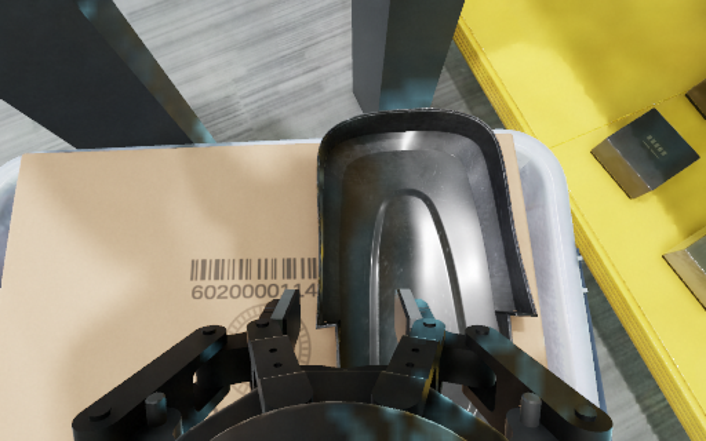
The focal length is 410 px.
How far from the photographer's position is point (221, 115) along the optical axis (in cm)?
101.8

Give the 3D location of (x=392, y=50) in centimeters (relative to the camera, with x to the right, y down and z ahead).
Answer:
(6.7, -29.2, 69.8)

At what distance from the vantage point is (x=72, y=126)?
1.804 feet

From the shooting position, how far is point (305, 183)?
0.34 m

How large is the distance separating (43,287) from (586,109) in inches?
33.63

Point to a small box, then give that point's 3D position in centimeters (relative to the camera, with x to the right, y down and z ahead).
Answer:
(639,168), at (47.1, -8.5, 67.0)

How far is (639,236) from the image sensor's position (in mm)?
698

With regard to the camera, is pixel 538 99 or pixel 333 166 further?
pixel 538 99

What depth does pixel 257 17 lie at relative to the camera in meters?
1.10

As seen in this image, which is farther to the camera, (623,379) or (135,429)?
(623,379)

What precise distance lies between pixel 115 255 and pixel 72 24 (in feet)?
0.88

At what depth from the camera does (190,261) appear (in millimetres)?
327

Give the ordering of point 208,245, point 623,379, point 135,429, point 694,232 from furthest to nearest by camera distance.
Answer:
point 623,379
point 694,232
point 208,245
point 135,429

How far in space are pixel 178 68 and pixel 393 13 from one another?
0.68 meters

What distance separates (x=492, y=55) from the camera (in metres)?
0.79

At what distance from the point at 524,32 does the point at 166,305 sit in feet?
2.69

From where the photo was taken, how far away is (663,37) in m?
0.81

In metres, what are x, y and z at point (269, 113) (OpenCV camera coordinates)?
(-0.209, -0.268, 1.018)
